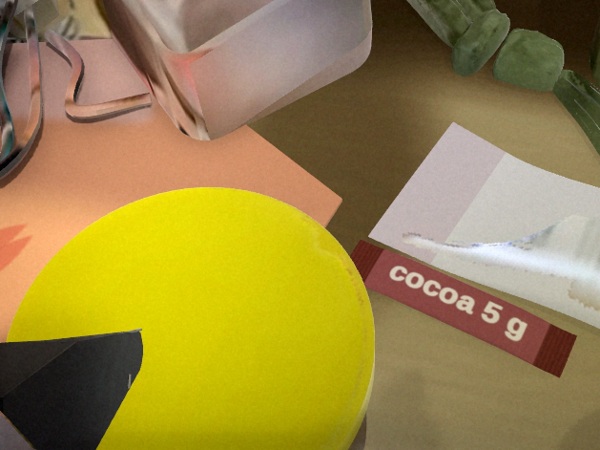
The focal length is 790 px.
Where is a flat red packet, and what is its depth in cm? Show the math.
Position in the image: (486, 321)
Edge pixels: (351, 254), (568, 356)
Apparent size = √((568 - 351)² + (356 - 254)²) = 240 px
True size ≈ 8.6 cm
Distance from the camera = focal length · true size / apparent size = 790 · 8.6 / 240 = 28.3 cm
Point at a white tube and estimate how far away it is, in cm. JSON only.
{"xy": [571, 248], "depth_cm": 27.6}
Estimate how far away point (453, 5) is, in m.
0.350
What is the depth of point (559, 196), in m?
0.297
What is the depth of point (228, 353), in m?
0.198
